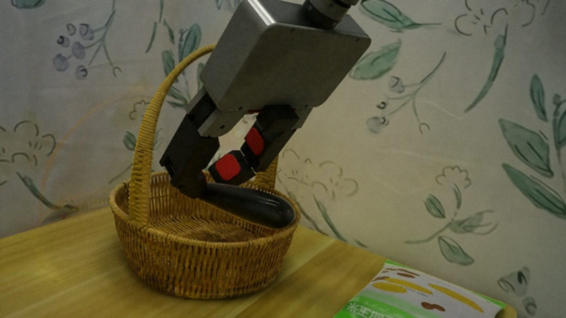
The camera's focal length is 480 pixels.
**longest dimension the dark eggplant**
12.6 cm.

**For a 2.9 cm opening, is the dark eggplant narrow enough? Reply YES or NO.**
NO.

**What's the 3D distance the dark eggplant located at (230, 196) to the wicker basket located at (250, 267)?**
9.5 cm.

